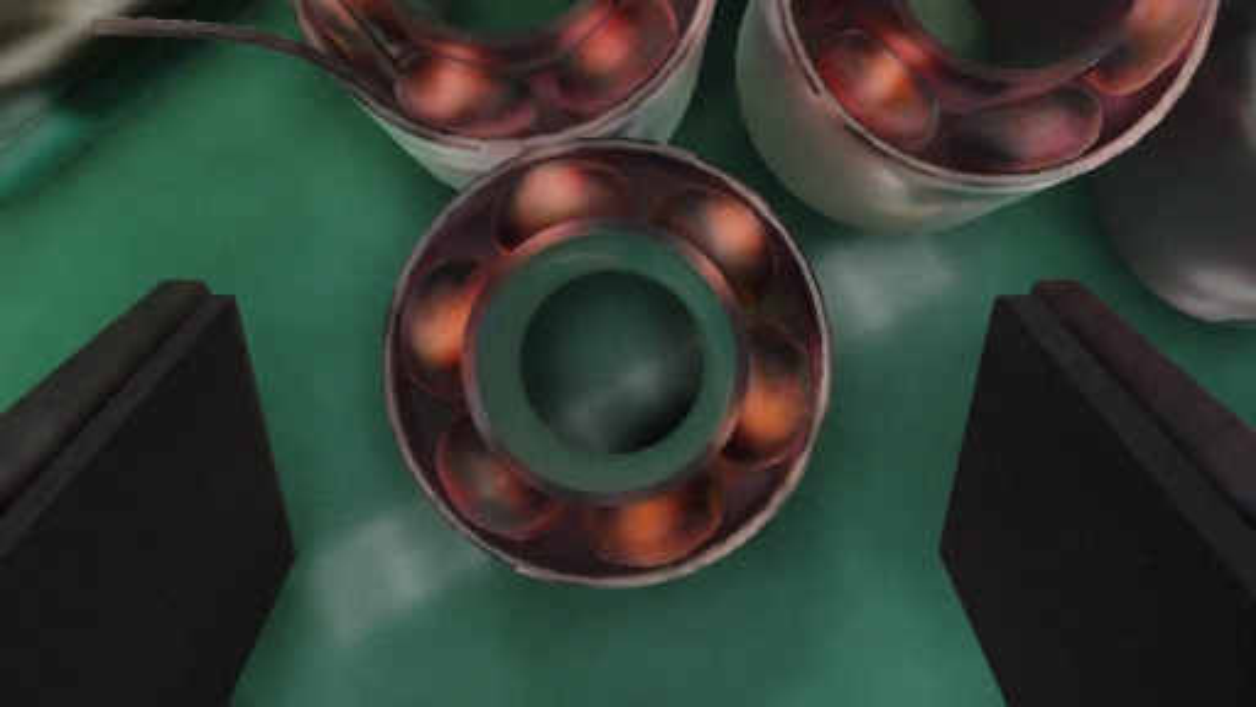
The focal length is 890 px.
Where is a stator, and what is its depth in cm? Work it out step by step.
Position in the image: (575, 526)
Edge pixels: (594, 137), (619, 586)
Size in the image = √((619 − 594)² + (586 − 137)²) = 450 px
Actual size ≈ 4.5 cm
Distance = focal length × actual size / size in the image = 890 × 4.5 / 450 = 8.9 cm
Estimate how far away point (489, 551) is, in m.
0.088
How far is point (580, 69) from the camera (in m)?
0.089
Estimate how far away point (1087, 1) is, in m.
0.096
